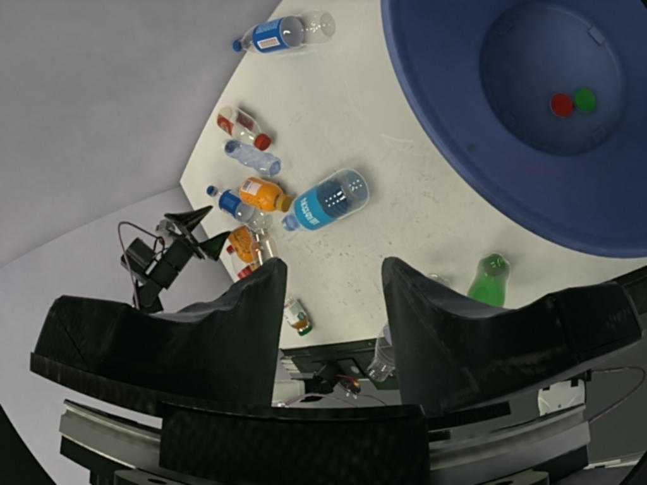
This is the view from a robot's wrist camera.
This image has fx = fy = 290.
Does reaching the surface at x=445, y=2 mean moving the hand left or right?
right
Left/right offset of the surface at x=445, y=168 with respect to the end effector in cm?
right by 17.5
Which of the surface at x=447, y=122 and the clear plastic bottle seen at x=326, y=211 is closer to the fingertips?
surface at x=447, y=122
how far do the fingers have to go forward to get to the surface at x=445, y=2
[cm]
16.9
